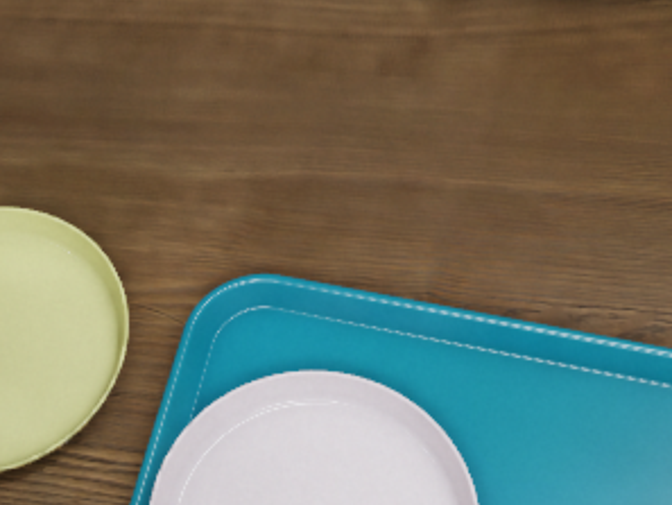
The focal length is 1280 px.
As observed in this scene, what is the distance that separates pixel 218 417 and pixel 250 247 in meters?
0.126

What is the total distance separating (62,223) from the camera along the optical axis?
804 mm

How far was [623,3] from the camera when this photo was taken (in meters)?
0.911

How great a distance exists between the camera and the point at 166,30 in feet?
2.984

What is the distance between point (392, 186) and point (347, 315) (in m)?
0.102

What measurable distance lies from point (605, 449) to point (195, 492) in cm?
23.6

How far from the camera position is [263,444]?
2.449 feet

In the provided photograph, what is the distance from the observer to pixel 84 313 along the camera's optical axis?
79.4 centimetres

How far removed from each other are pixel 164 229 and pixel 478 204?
7.96 inches

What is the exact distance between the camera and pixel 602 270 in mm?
809

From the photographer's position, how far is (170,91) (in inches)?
34.77

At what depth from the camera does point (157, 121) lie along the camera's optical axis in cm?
87.1

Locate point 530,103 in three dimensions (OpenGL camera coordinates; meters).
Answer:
(0.126, 0.098, -0.872)

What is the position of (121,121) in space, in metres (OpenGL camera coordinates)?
(-0.148, 0.090, -0.872)
